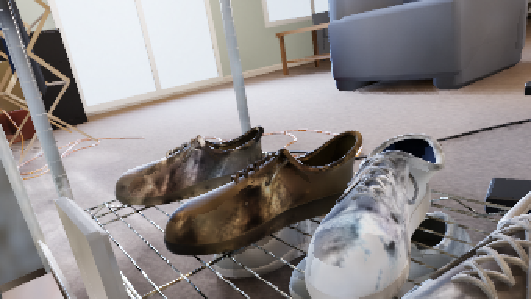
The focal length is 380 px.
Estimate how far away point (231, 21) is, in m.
0.75
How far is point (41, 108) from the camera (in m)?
0.59
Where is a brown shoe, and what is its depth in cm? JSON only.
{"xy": [210, 223], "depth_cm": 43.6}
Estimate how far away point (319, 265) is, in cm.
32.3
